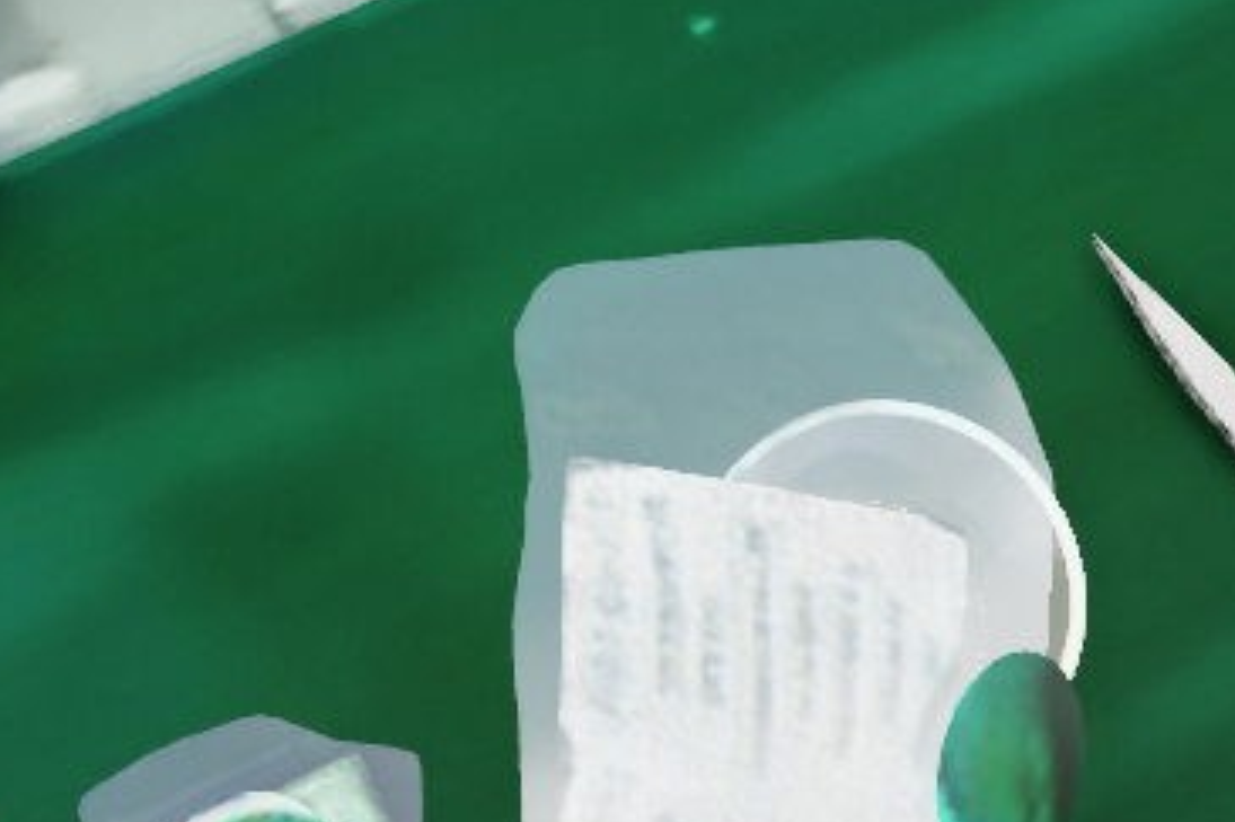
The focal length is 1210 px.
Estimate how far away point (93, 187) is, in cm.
31.0
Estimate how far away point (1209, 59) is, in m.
0.31
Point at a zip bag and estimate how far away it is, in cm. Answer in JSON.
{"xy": [752, 695], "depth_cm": 16.0}
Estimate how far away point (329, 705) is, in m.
0.27
